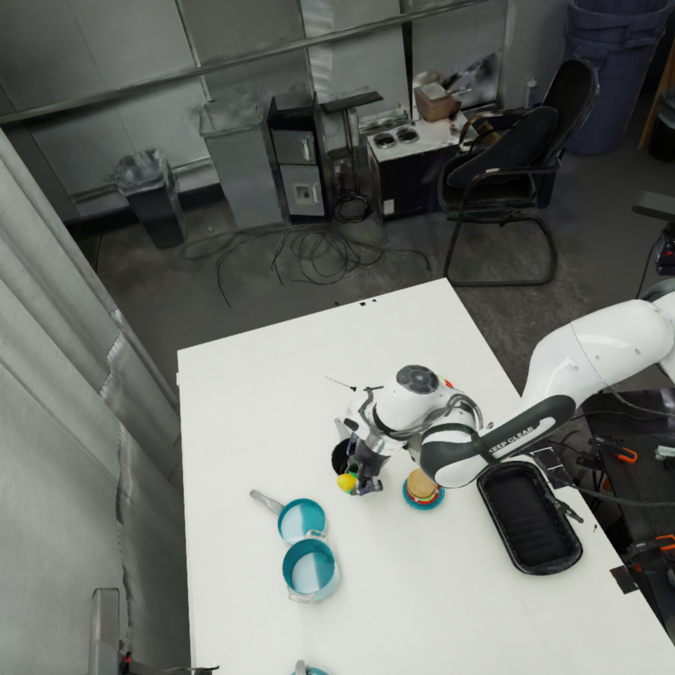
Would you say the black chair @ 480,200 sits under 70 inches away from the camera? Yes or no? no
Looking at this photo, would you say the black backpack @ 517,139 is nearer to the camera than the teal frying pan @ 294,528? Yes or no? no
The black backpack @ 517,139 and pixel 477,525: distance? About 74.1 inches, straight-line.
